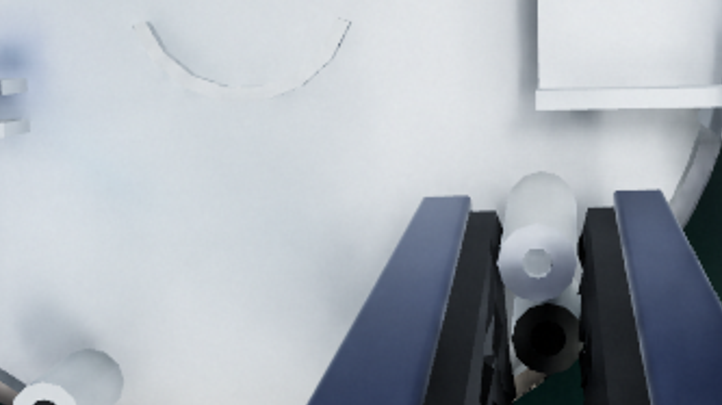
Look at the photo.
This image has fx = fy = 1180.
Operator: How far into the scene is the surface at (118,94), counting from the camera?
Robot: 105 millimeters
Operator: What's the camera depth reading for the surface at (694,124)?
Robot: 97 millimeters
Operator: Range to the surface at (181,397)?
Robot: 108 millimeters
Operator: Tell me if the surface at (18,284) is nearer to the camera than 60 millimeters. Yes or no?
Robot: No
